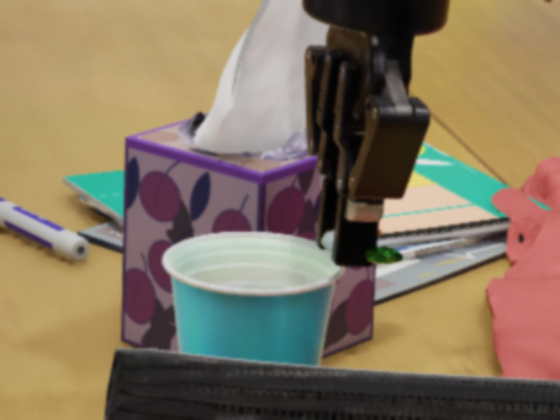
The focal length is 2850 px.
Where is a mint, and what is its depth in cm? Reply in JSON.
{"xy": [376, 254], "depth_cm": 146.7}
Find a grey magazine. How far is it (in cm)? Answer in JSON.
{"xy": [429, 264], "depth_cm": 186.8}
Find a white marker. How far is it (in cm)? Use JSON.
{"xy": [44, 234], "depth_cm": 186.7}
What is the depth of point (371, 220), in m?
1.46
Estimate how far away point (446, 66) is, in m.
2.38
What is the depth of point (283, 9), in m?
1.65
